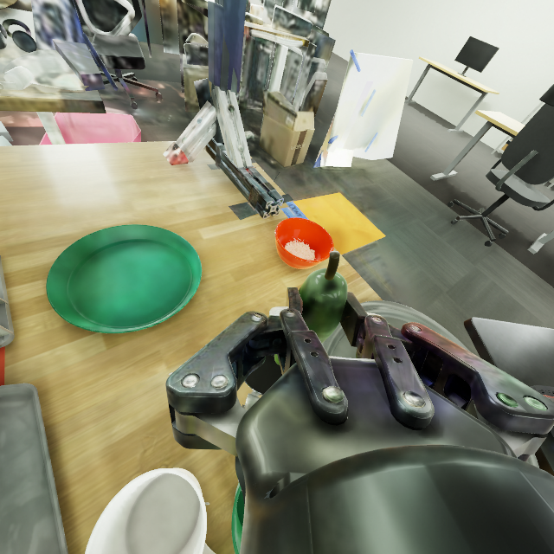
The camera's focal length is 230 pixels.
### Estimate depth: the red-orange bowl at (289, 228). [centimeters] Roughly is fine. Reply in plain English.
The z-distance from the camera to the red-orange bowl at (289, 228) is 45 cm.

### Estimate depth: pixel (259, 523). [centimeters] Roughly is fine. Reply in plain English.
The z-distance from the camera to pixel (259, 523) is 4 cm.

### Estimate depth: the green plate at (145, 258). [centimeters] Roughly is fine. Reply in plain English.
The z-distance from the camera to the green plate at (145, 258) is 37 cm.

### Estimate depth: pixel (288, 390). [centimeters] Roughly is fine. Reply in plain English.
The z-distance from the camera to pixel (288, 390) is 8 cm.

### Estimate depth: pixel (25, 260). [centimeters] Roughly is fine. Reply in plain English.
The z-distance from the camera to pixel (25, 260) is 32 cm.

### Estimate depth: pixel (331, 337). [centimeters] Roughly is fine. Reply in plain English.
The z-distance from the camera to pixel (331, 337) is 36 cm.

